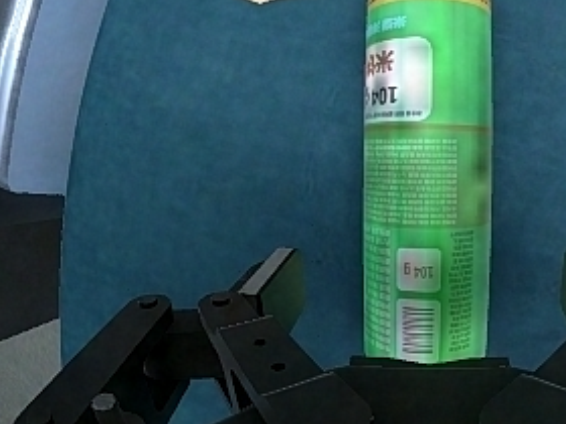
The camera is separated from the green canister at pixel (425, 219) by 7.6 in.
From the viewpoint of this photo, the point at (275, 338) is 3.4 in away.
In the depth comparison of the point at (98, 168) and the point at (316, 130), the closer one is the point at (316, 130).
